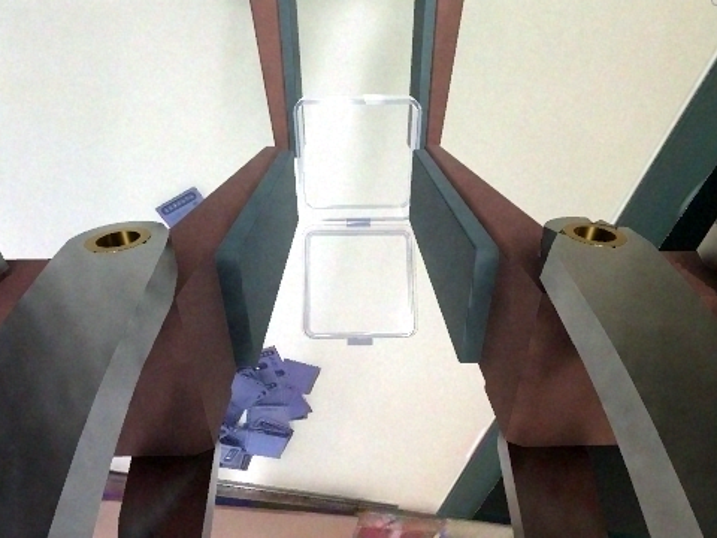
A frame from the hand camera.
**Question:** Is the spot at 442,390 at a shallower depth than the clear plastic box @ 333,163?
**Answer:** nope

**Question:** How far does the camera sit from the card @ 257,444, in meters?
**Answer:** Looking through the camera, the card @ 257,444 is about 0.368 m away.

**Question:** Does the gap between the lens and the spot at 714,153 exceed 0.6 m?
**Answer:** nope

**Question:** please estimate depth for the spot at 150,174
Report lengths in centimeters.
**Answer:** The range from the camera to the spot at 150,174 is 25.5 cm.

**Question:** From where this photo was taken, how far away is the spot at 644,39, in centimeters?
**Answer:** The spot at 644,39 has a depth from the camera of 22.5 cm.

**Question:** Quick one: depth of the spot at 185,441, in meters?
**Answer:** The spot at 185,441 sits 0.048 m from the camera.

